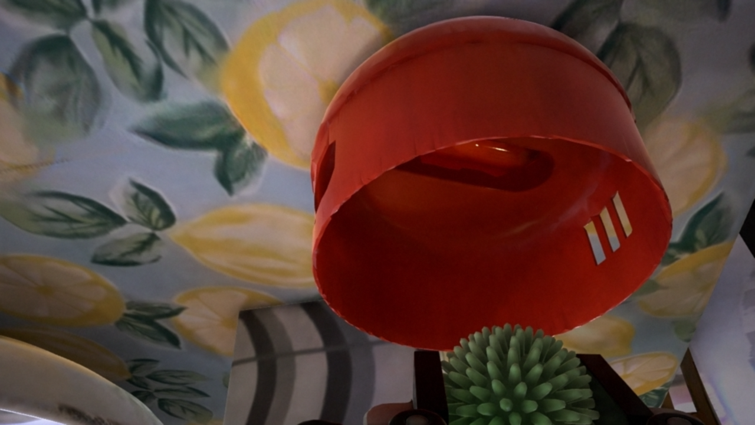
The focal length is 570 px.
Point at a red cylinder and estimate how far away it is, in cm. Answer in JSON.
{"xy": [456, 195], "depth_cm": 24.1}
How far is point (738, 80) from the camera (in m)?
0.225
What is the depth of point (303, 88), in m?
0.220
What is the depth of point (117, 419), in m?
0.303
